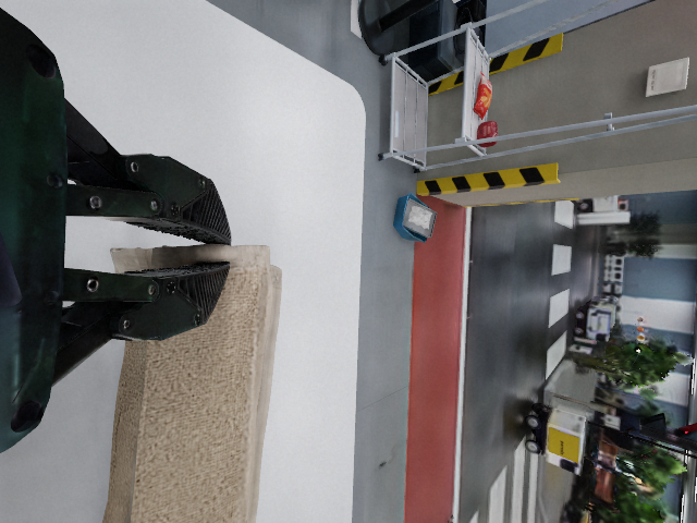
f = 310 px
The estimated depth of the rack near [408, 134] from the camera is 72.4 in.
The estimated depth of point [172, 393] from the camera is 7.9 in.
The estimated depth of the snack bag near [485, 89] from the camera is 60.8 in.
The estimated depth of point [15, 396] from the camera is 2.3 in.
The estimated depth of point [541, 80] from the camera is 62.4 in.
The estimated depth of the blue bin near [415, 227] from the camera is 76.3 in.
